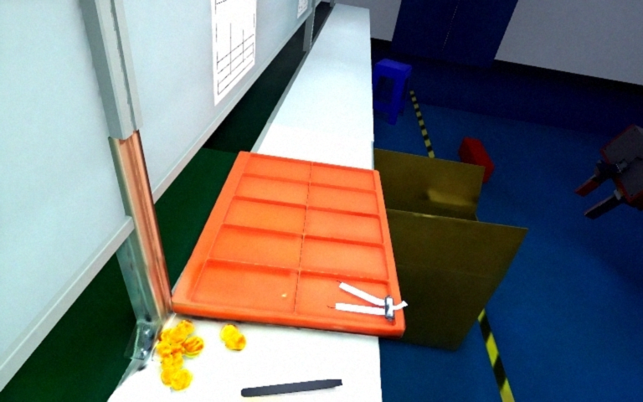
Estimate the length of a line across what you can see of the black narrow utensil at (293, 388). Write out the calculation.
Physical size ≈ 14.6 cm
Edge pixels: (241, 394), (342, 384)
Size in the image = √((342 − 241)² + (394 − 384)²) = 101 px
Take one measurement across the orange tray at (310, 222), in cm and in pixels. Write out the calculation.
Physical size ≈ 38.6 cm
Edge pixels: (202, 231), (393, 254)
Size in the image = √((393 − 202)² + (254 − 231)²) = 192 px
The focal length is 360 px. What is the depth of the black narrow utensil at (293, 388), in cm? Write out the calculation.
Depth = focal length × physical size ÷ size in the image = 360 × 14.6 ÷ 101 = 52.0 cm
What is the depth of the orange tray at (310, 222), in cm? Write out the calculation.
Depth = focal length × physical size ÷ size in the image = 360 × 38.6 ÷ 192 = 72.4 cm
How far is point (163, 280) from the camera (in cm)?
54.7
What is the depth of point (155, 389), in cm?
49.3
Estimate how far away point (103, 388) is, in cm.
49.1
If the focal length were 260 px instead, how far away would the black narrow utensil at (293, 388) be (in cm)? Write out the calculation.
Depth = focal length × physical size ÷ size in the image = 260 × 14.6 ÷ 101 = 37.6 cm
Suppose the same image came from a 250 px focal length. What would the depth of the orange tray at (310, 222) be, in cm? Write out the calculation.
Depth = focal length × physical size ÷ size in the image = 250 × 38.6 ÷ 192 = 50.3 cm
